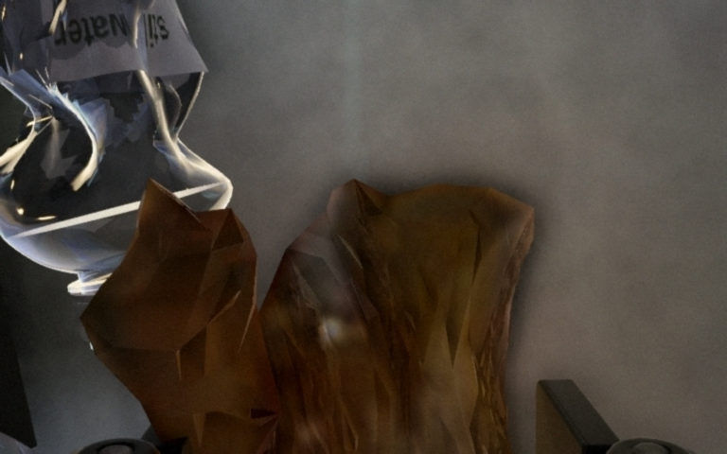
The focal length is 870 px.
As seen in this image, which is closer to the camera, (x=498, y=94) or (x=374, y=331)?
(x=374, y=331)

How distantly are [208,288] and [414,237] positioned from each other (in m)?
0.061

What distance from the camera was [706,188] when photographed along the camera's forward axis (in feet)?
0.596

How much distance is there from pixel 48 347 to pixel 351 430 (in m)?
0.098

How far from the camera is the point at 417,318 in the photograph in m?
0.175

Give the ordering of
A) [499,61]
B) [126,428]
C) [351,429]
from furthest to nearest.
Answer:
[126,428] → [499,61] → [351,429]

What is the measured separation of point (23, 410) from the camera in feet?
0.649

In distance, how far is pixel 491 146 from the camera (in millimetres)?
192

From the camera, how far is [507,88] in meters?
0.189

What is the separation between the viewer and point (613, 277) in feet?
0.617

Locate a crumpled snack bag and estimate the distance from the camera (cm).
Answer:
(362,344), 16.7 cm

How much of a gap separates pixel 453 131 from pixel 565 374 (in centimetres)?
5.9

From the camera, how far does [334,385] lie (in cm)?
16.5

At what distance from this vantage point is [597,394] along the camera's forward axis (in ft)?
0.628

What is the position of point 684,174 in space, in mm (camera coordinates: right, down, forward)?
(67, -11, 182)

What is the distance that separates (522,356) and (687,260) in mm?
41

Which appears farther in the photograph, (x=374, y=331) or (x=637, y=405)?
(x=637, y=405)

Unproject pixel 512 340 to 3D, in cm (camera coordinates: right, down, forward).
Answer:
(3.3, 2.5, 19.5)
